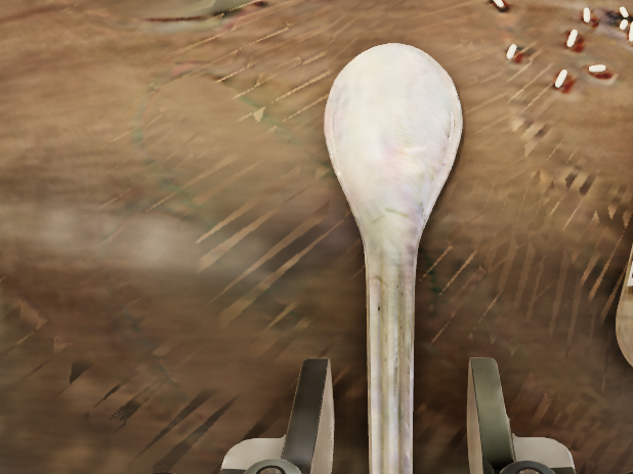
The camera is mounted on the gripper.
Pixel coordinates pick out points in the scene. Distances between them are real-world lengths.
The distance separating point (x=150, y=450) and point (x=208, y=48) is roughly 118 mm.
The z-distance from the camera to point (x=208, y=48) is 187 mm.
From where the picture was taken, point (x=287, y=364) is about 178 mm away.
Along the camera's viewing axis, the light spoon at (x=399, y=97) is 168 mm out.
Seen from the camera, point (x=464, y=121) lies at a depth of 176 mm.
